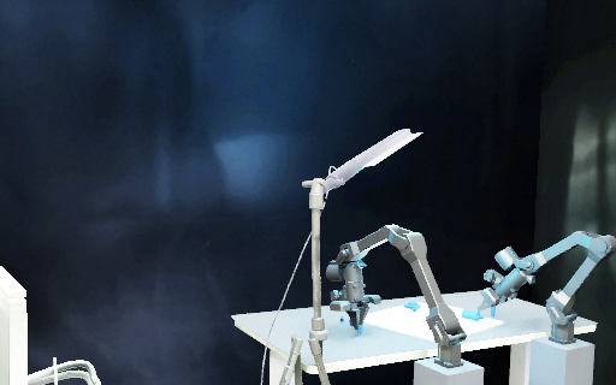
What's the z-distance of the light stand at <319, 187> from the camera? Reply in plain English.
Roughly 199 cm from the viewpoint.
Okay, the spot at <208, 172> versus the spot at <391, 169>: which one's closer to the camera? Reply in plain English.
It's the spot at <208, 172>.
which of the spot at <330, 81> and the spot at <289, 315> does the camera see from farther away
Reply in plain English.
It's the spot at <330, 81>.
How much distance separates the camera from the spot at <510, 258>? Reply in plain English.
Roughly 244 cm from the viewpoint.
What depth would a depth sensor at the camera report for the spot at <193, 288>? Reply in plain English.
The spot at <193, 288> sits about 284 cm away.
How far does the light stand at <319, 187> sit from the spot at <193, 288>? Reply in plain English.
Just about 105 cm.
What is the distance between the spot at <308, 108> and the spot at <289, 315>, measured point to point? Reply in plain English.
The distance is about 91 cm.
